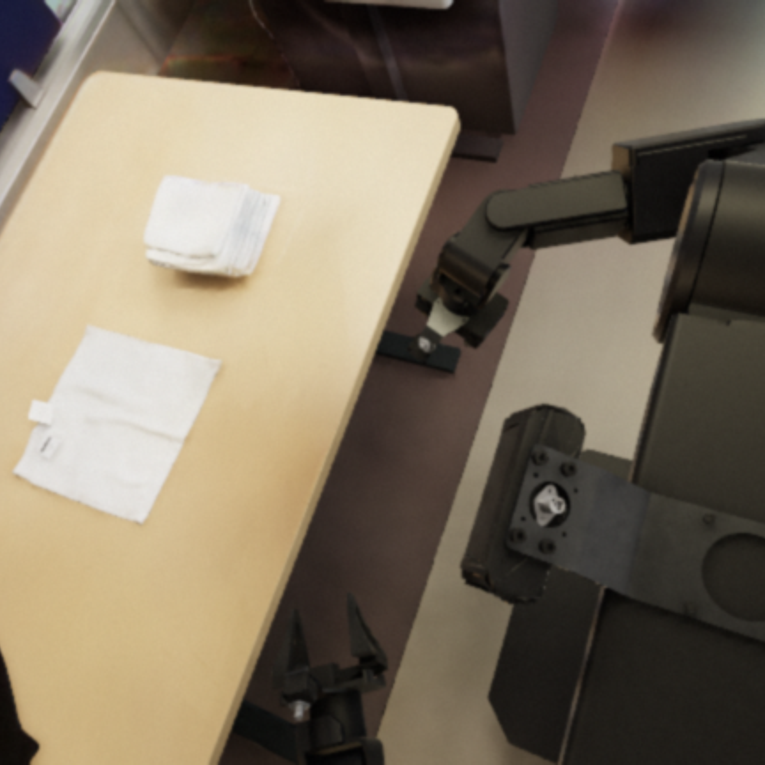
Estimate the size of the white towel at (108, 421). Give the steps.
Actual size ≈ 29.6 cm
Edges: (72, 499), (146, 342)
Apparent size = √((146 − 72)² + (499 − 342)²) = 174 px
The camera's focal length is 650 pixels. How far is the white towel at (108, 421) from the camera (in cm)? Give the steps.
Distance = focal length × actual size ÷ apparent size = 650 × 29.6 ÷ 174 = 110.6 cm
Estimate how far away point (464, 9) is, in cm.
163.2
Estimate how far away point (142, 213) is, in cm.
128.6
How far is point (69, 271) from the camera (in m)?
1.283
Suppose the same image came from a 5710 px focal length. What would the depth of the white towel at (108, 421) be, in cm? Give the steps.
Distance = focal length × actual size ÷ apparent size = 5710 × 29.6 ÷ 174 = 971.4 cm
